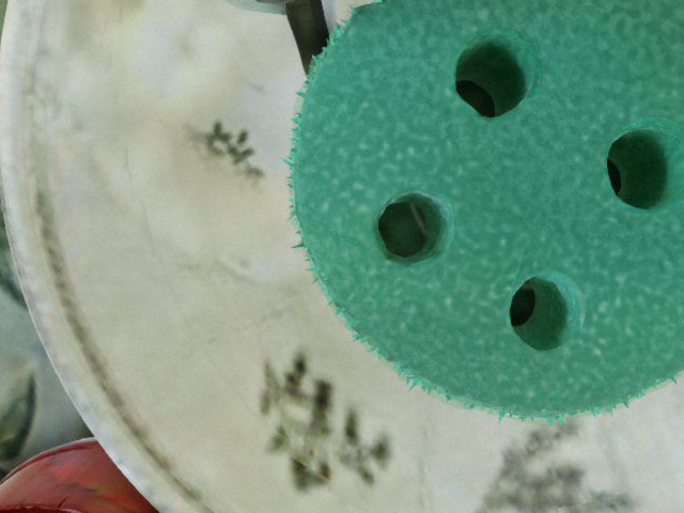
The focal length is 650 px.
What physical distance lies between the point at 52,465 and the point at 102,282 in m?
0.07

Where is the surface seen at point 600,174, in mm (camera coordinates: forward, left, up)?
(124, -49, 16)

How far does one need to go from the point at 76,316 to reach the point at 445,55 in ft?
0.48

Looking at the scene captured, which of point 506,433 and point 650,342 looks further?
point 506,433

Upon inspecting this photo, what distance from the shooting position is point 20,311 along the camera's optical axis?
0.28 metres

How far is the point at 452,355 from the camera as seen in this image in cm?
12.8

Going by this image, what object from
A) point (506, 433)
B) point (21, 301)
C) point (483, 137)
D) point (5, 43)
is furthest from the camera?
point (21, 301)

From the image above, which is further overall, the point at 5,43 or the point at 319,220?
the point at 5,43

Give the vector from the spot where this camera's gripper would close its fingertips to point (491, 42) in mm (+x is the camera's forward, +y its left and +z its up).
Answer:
(-31, 11, -4)

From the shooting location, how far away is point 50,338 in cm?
20.5

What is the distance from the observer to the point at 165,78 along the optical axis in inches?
9.47

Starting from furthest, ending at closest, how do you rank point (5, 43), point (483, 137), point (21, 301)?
1. point (21, 301)
2. point (5, 43)
3. point (483, 137)

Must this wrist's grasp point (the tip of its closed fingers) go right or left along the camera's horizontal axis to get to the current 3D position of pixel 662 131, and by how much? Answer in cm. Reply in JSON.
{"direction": "right", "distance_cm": 2.2}

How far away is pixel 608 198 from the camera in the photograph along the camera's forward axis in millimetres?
124

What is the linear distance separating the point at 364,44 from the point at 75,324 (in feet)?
0.45

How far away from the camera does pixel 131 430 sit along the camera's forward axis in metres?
0.21

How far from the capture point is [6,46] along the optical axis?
7.91 inches

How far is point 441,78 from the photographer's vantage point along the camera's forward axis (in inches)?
4.88

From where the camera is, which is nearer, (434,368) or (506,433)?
(434,368)

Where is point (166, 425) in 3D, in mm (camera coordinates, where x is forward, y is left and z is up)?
(217, 58, -56)

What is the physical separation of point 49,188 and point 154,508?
4.24 inches

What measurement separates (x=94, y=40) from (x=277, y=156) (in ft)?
0.25

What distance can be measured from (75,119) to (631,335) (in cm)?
18.2

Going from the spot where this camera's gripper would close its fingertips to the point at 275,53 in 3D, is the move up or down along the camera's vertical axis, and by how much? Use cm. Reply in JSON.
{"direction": "up", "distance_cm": 3.1}

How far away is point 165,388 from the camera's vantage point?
22.4 cm

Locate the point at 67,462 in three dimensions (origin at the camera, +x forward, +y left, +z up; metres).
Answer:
(0.231, 0.096, -0.072)

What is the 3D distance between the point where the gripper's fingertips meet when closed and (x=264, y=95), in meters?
0.12
